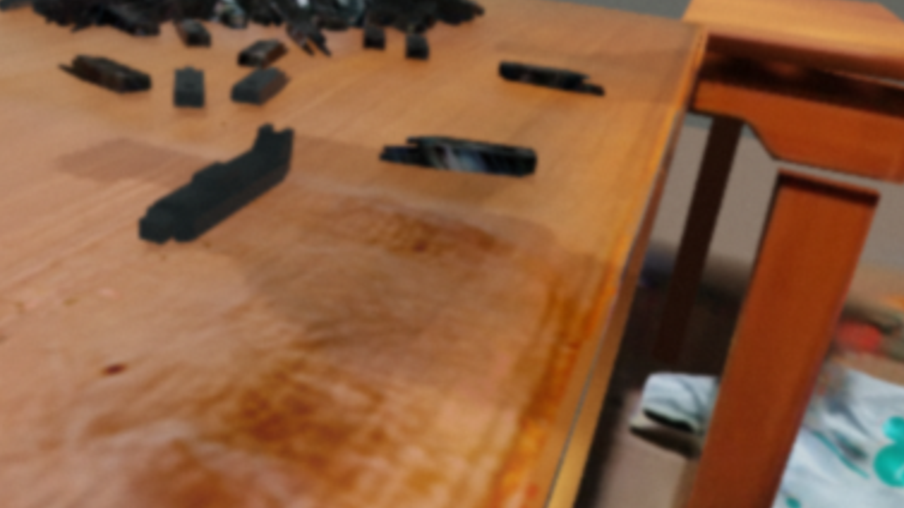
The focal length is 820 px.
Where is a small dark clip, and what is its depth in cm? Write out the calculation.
Position in the image: (485, 159)
Edge pixels: (383, 147), (537, 162)
Size in the image = sqrt((537 - 383)^2 + (162 - 147)^2) = 155 px
Actual size: about 5.8 cm
Distance from the camera = focal length * actual size / size in the image = 820 * 5.8 / 155 = 30.7 cm
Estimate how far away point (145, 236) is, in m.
0.224
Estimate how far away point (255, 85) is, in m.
0.362
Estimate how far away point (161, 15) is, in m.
0.501
